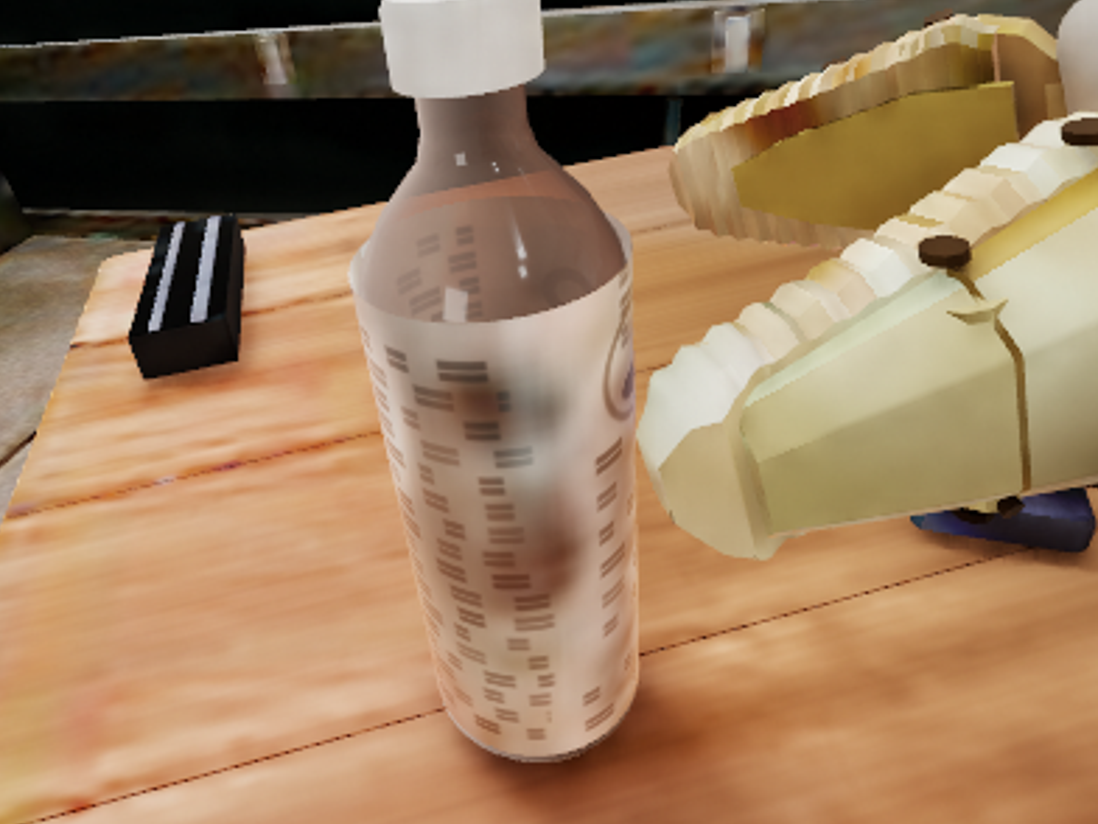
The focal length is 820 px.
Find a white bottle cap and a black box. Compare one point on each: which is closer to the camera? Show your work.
White bottle cap: pixel (463, 26), depth: about 14.9 cm
Black box: pixel (175, 318), depth: about 46.5 cm
Depths: 14.9 < 46.5
Answer: white bottle cap
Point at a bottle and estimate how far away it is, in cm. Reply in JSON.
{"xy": [502, 371], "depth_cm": 16.8}
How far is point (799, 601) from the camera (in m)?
0.287
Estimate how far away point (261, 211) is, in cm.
188.5
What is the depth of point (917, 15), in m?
1.121
